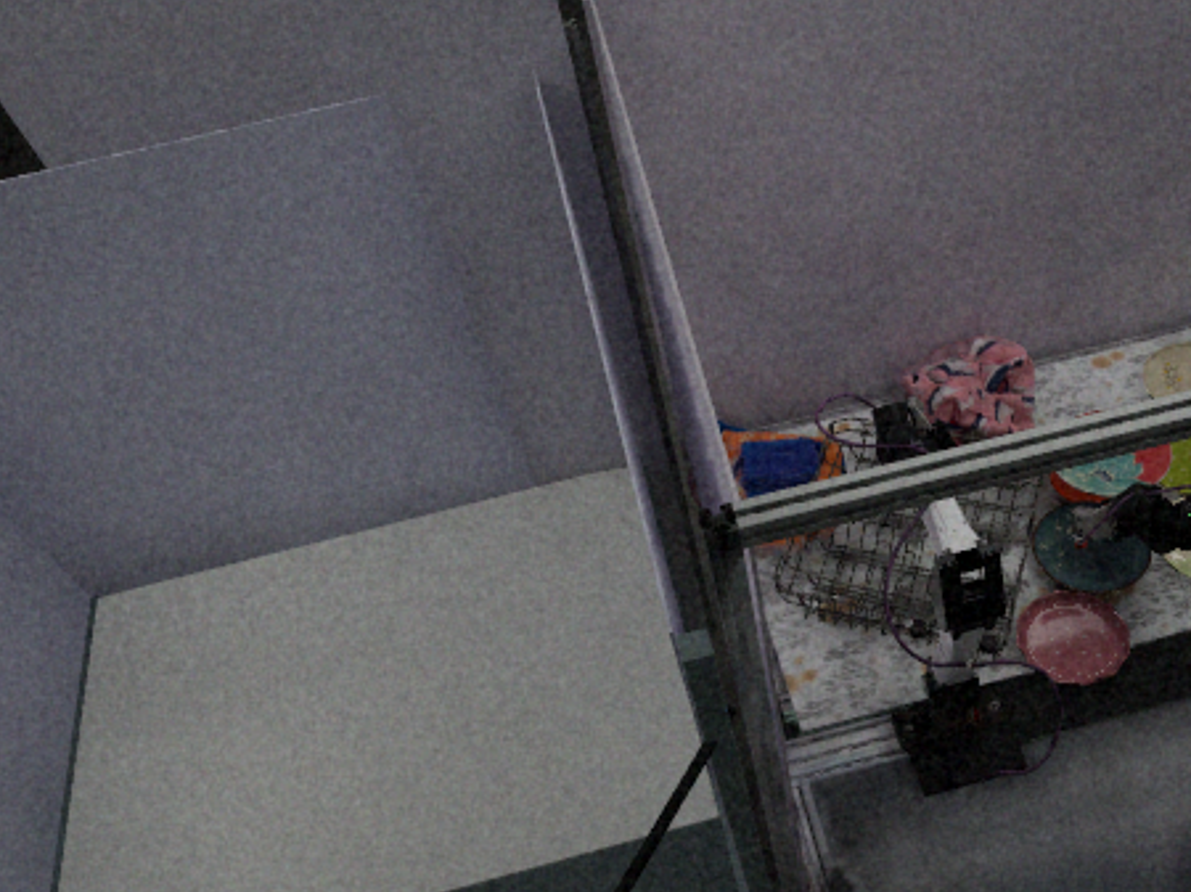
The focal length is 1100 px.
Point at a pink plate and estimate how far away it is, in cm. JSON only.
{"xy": [1075, 644], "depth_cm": 196.4}
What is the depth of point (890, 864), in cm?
177.7
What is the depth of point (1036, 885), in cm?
173.4
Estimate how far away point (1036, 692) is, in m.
1.929
